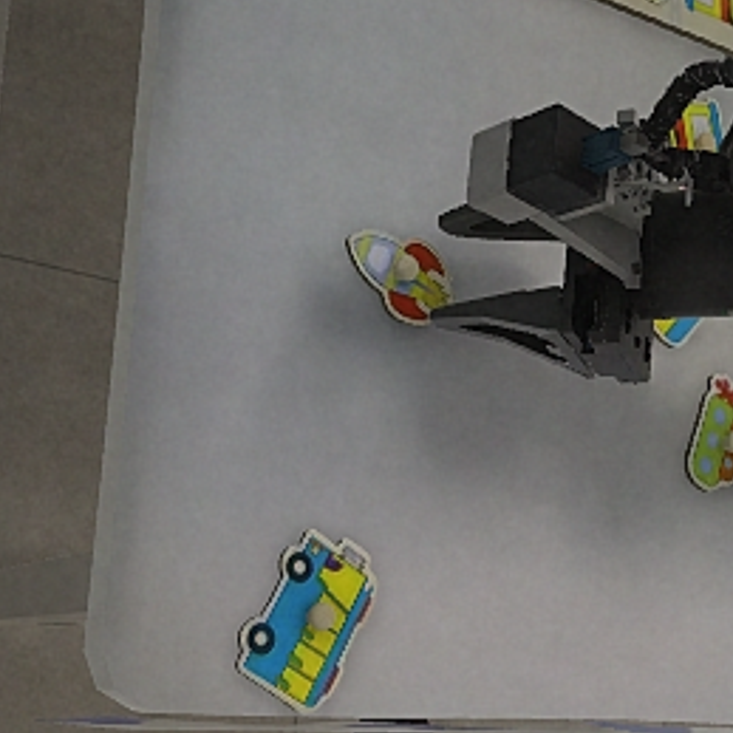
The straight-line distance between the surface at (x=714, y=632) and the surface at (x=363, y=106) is 0.36 m.
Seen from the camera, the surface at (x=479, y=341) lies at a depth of 0.65 m.
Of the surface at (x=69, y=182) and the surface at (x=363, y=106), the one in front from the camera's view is the surface at (x=363, y=106).
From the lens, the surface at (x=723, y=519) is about 0.73 m away.
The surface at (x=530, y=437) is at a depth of 0.66 m.
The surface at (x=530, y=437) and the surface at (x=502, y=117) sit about 0.18 m from each other.
